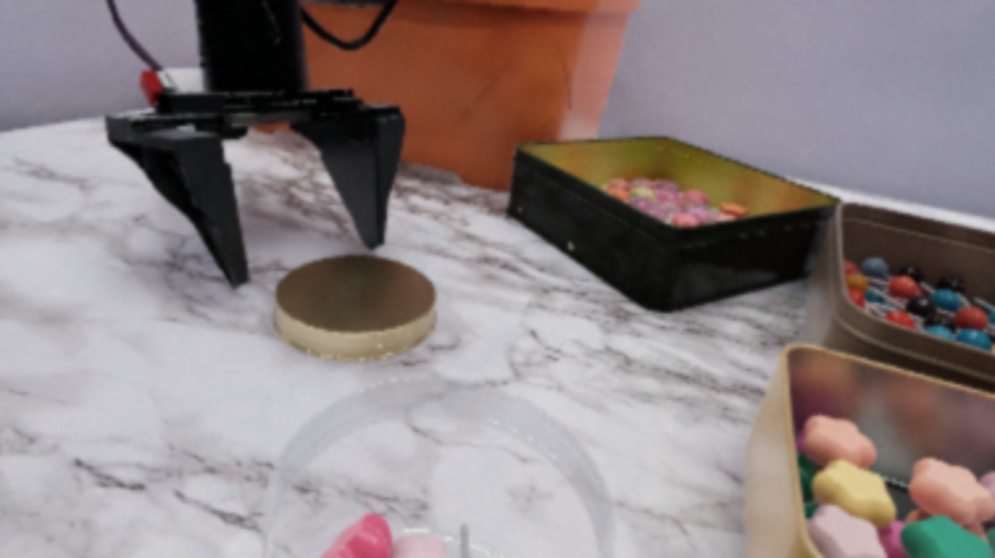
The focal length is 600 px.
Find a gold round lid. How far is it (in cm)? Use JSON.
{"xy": [330, 309], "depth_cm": 29.2}
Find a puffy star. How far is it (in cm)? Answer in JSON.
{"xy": [867, 504], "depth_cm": 18.9}
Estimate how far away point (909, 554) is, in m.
0.18
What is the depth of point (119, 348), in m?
0.27
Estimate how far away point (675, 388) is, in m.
0.28
